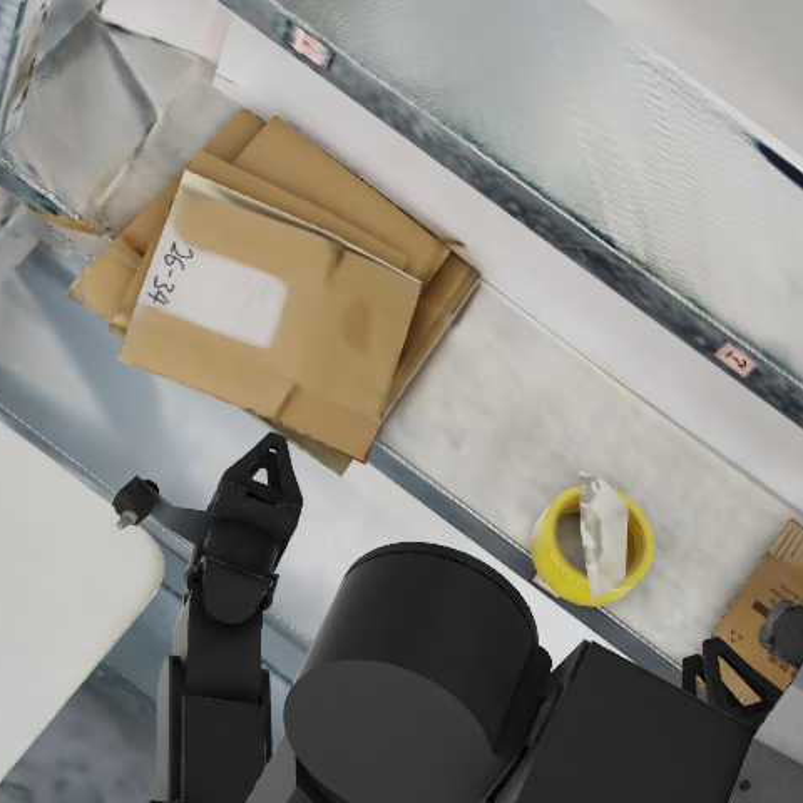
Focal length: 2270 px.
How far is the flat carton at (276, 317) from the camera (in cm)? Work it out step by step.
Actual size ≈ 22.4 cm
Edges: (150, 264), (396, 368)
Apparent size = √((396 - 150)² + (368 - 264)²) = 267 px
Depth = focal length · actual size / apparent size = 2270 · 22.4 / 267 = 190.4 cm
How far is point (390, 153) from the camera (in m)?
1.96
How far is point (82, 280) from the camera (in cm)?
191.9
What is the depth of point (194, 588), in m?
1.72
